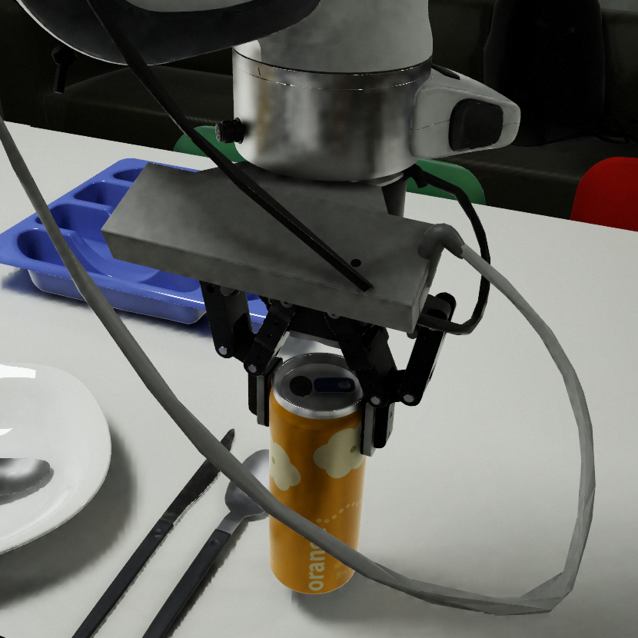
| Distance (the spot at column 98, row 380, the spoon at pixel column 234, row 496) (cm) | 19.6 |
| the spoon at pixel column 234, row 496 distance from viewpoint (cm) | 60.5 |
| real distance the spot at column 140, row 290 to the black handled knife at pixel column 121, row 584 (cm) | 31.2 |
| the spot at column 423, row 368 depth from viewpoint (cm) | 40.8 |
